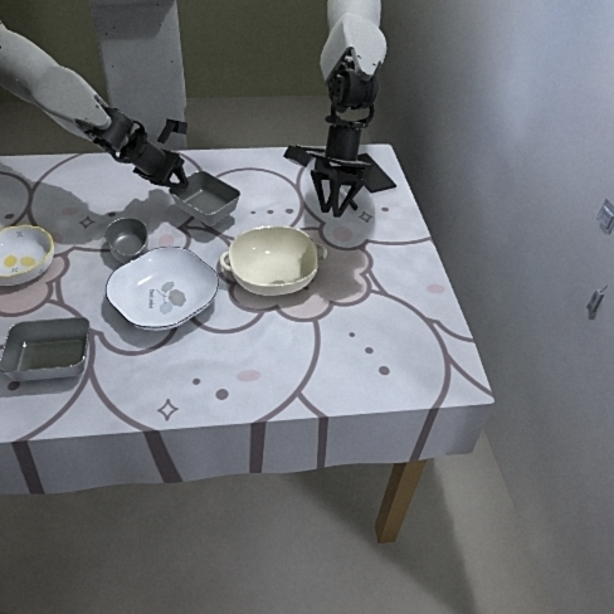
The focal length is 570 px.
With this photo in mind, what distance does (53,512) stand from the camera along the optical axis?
1.530 metres

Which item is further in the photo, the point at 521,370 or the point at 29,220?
the point at 521,370

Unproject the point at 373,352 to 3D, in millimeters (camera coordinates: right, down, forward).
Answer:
(114, 75, 1004)

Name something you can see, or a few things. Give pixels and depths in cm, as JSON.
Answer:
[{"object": "dark grey rectangular tray", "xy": [196, 201], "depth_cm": 121.1}, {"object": "cream bowl", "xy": [283, 249], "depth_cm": 115.5}, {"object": "small grey oval bowl", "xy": [121, 237], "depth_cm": 115.7}, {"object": "white leaf print dish", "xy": [149, 290], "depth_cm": 106.7}, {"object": "yellow rimmed bowl", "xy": [25, 244], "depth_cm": 112.8}]

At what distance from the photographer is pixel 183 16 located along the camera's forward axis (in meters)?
2.663

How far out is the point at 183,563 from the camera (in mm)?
1472

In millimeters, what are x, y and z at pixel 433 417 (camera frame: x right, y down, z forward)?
(205, 174, 957)

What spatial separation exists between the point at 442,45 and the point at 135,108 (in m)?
1.039

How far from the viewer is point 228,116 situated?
2.889 metres

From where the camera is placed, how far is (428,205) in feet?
6.724

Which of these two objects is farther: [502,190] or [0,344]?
[502,190]

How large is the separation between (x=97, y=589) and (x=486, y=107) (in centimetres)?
156.9

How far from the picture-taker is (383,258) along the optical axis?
116.2 centimetres

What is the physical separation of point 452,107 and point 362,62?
0.961 meters

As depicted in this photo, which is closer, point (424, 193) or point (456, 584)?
point (456, 584)

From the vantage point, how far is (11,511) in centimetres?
152.6

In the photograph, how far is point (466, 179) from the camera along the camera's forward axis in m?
1.704

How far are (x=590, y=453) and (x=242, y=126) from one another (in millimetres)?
2212
